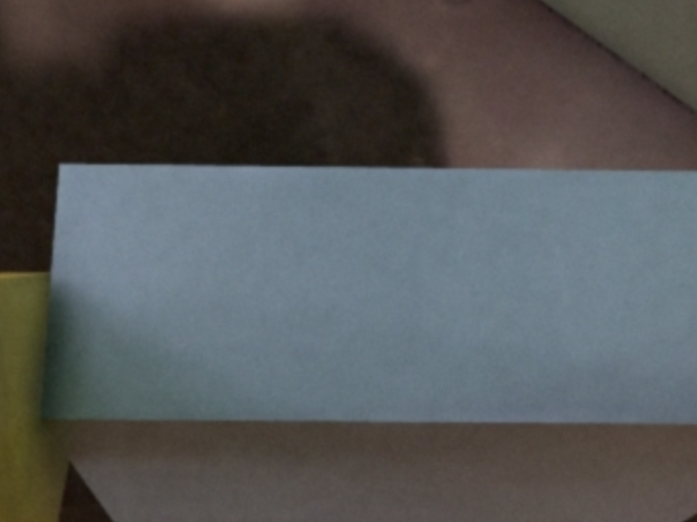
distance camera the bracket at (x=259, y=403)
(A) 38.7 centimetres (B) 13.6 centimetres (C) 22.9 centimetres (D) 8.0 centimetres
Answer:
D
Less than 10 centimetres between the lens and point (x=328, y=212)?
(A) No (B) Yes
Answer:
B
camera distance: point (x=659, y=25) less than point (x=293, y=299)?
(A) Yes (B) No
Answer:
B
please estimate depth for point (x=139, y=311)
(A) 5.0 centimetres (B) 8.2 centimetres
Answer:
B
